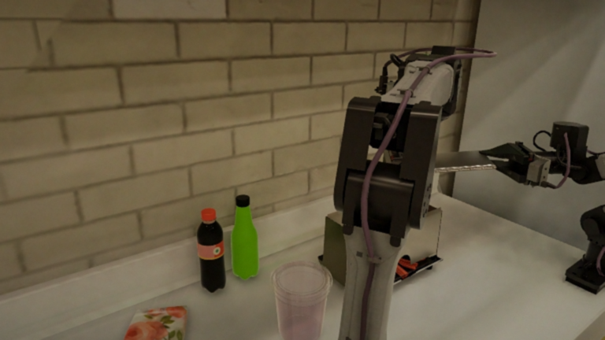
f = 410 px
Along the camera's viewing axis, the silver metallic box at pixel (458, 164) is 40.6in out.
The cola bottle at pixel (207, 231) sits 32.5in from the camera.
The surface at (5, 153) has a depth from the camera of 25.8in.
Ranking the surface at (528, 91) and the surface at (342, 284) by depth, the farther comes out as the surface at (528, 91).
Measured from the camera, the green soda bottle at pixel (247, 268) is 35.6in away.
The depth at the surface at (202, 145) is 33.7in.
Judging by eye, the surface at (523, 120) is 46.6in from the camera.
